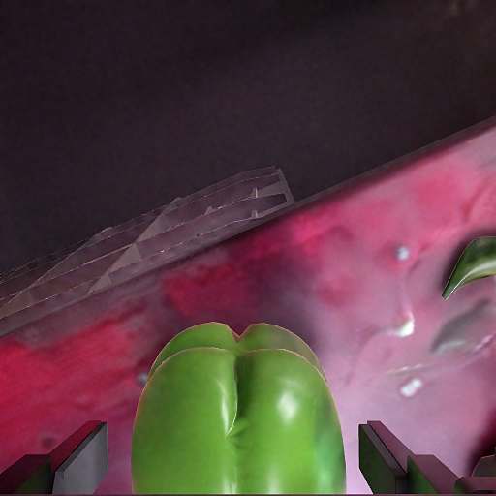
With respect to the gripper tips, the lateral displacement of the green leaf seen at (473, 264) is 8.1 centimetres right.
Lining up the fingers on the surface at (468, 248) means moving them 7.9 centimetres right and 6.4 centimetres up.
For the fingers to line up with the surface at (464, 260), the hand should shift 7.8 centimetres right.
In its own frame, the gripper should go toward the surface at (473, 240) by 8.1 centimetres right and 6.6 centimetres up.
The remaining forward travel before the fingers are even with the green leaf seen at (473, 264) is 0.8 centimetres.
